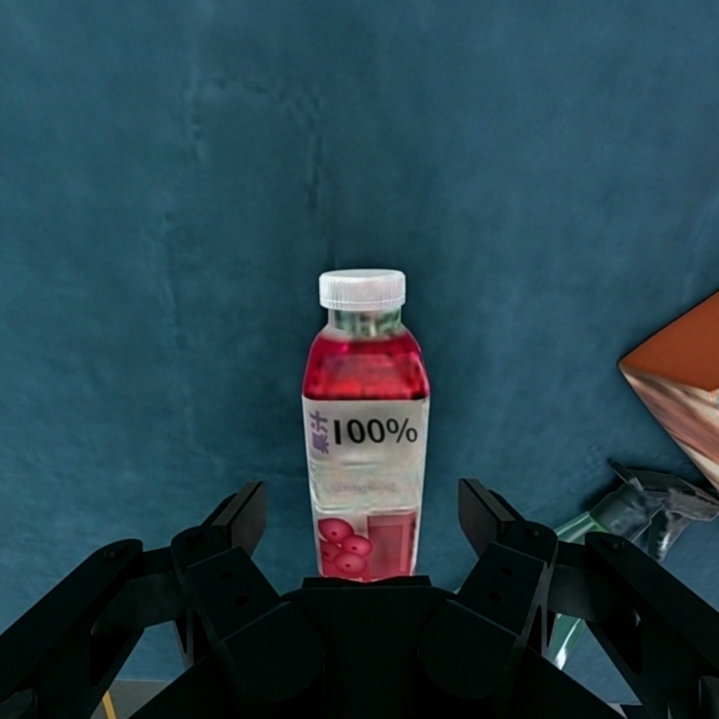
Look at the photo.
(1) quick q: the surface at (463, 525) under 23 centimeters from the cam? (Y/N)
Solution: Y
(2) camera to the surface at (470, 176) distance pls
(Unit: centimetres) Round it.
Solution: about 15 centimeters
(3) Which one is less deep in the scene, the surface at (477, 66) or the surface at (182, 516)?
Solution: the surface at (477, 66)
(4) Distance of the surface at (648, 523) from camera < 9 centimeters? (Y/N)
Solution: N
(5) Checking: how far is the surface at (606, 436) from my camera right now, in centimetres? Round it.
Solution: about 21 centimeters
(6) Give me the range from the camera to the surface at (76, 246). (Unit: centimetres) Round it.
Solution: about 16 centimeters
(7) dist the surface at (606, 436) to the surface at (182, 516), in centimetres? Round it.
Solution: about 31 centimeters
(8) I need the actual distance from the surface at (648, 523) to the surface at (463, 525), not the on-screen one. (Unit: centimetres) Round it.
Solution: about 17 centimeters
